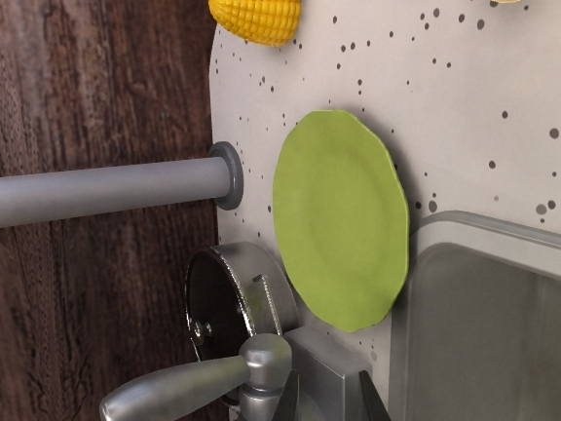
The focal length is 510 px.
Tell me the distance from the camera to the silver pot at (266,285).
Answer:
26.1 centimeters.
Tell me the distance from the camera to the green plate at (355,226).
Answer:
22.1 centimeters.
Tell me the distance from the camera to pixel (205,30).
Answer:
33.4 centimeters.
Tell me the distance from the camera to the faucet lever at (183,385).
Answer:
20.4 centimeters.
